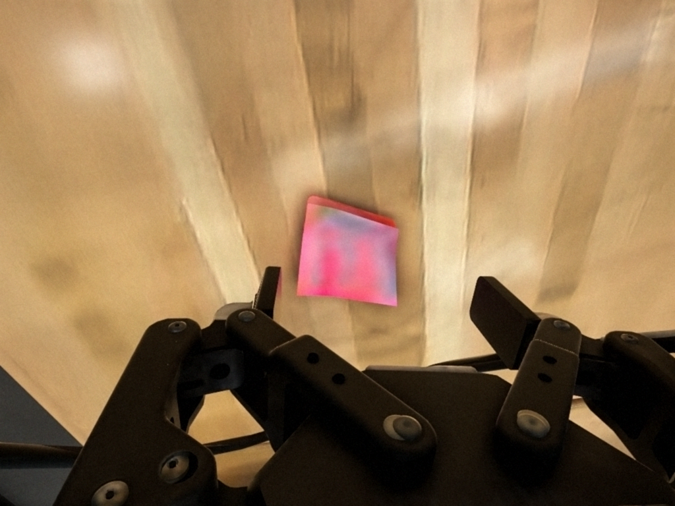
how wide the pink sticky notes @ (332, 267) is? 5.7 centimetres
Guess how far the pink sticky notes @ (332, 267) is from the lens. 22.2 centimetres
